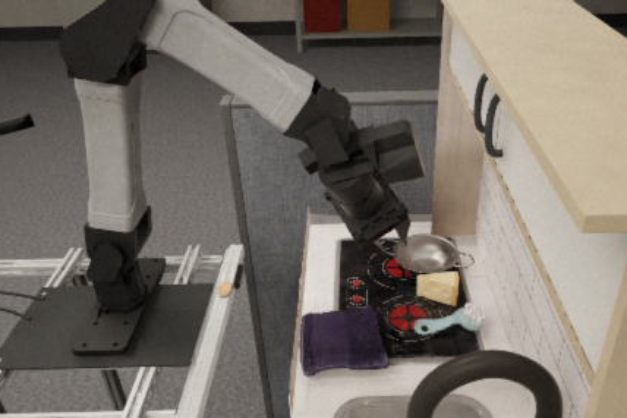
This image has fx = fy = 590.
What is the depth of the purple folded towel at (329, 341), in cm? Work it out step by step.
Physical span ≈ 10.5 cm
Edge pixels: (298, 345), (380, 337)
Span in pixels = √((380 - 298)² + (345 - 337)²) = 82 px
Depth = focal length × physical span / span in pixels = 590 × 10.5 / 82 = 75.5 cm
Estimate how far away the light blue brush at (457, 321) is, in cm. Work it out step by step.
Physical span ≈ 9.1 cm
Edge pixels: (420, 334), (484, 312)
Span in pixels = √((484 - 420)² + (334 - 312)²) = 68 px
Depth = focal length × physical span / span in pixels = 590 × 9.1 / 68 = 79.0 cm
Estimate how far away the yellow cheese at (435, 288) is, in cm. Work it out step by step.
Physical span ≈ 5.9 cm
Edge pixels: (417, 288), (458, 288)
Span in pixels = 458 - 417 = 41 px
Depth = focal length × physical span / span in pixels = 590 × 5.9 / 41 = 84.9 cm
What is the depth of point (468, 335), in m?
0.777
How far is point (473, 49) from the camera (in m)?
0.434
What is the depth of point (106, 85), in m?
0.631
